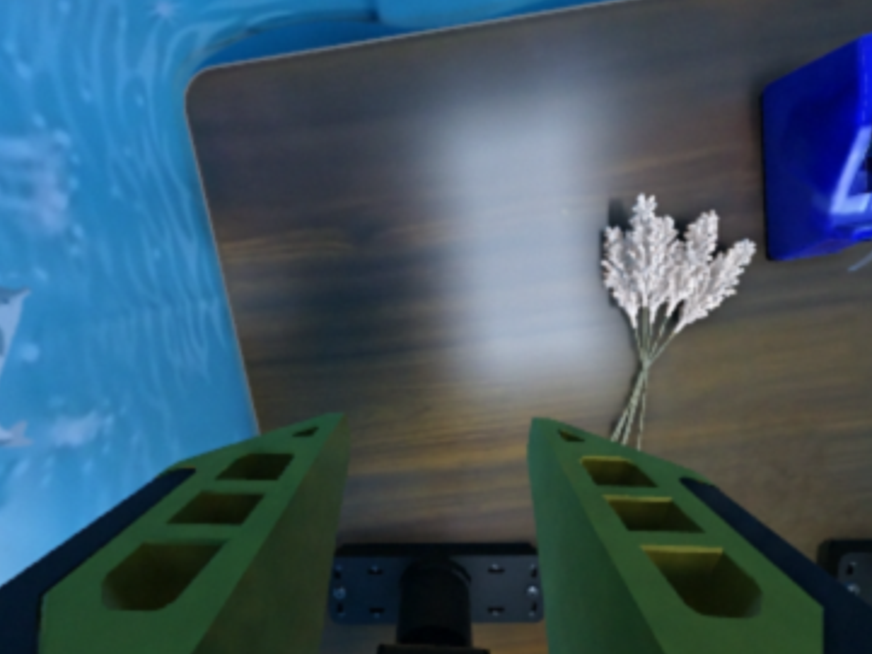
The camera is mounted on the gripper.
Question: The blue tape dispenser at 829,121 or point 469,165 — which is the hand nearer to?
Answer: Point 469,165.

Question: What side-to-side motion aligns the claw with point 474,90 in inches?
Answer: Right by 0.9 in.

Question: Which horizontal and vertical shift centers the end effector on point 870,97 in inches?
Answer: Right by 10.4 in, up by 3.2 in.

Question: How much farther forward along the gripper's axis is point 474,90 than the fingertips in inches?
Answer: 10.7 in.

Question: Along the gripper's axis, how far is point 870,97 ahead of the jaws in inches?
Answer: 7.6 in.

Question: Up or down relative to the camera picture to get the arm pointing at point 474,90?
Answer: Up.

